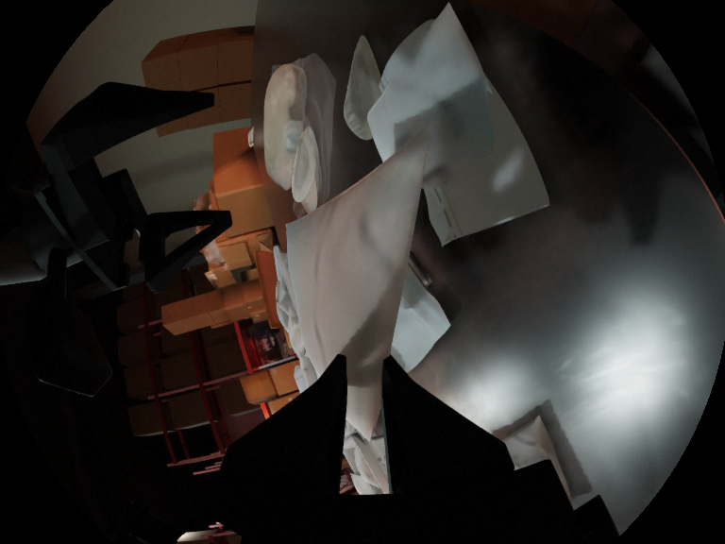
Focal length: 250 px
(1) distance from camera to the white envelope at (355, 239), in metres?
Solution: 0.080 metres.
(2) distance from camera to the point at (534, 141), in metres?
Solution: 0.121 metres.
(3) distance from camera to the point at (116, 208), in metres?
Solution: 0.114 metres.
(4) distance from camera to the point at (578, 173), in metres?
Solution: 0.103 metres.
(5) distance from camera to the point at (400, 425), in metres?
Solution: 0.061 metres.
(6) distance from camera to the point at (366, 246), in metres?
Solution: 0.078 metres.
